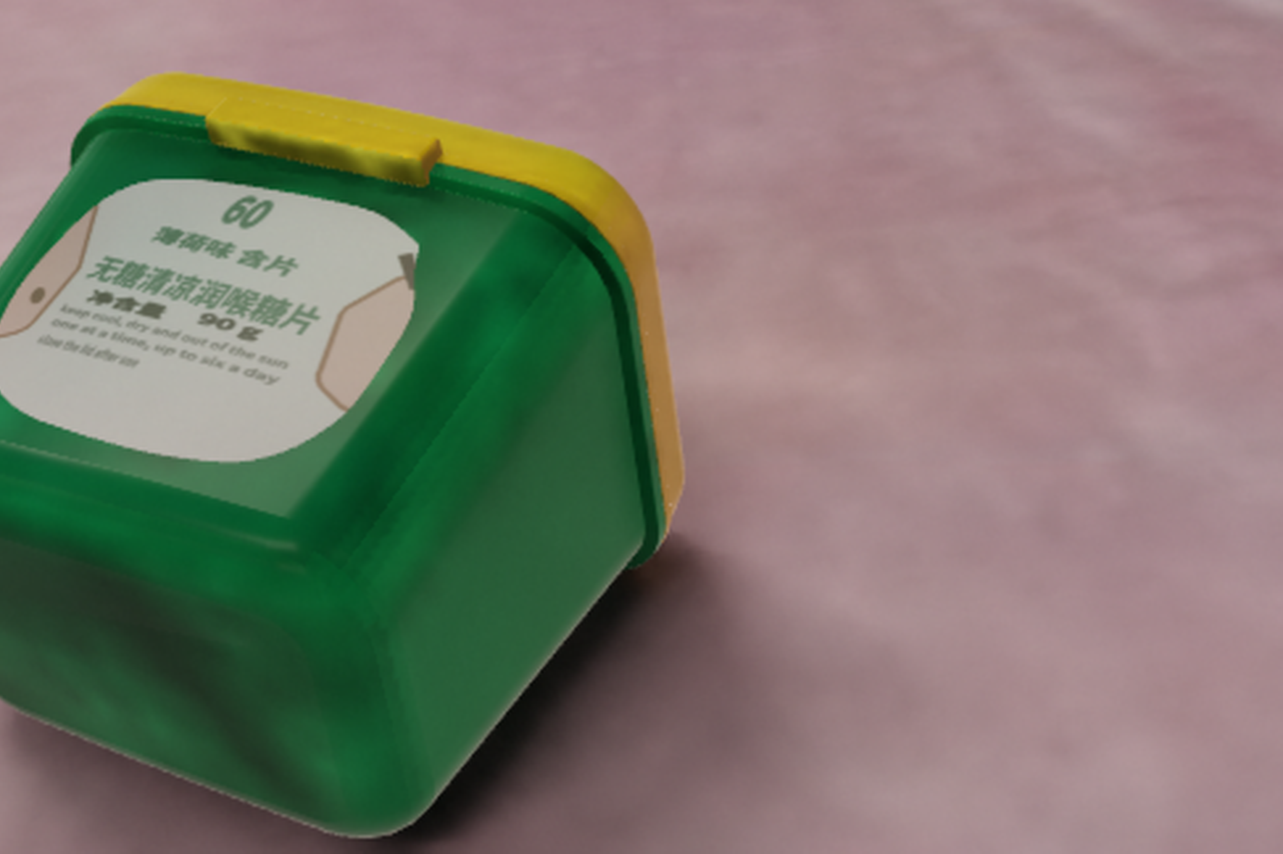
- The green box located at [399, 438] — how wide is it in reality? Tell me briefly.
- 8.9cm wide.
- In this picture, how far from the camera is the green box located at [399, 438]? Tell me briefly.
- Roughly 20.5cm.
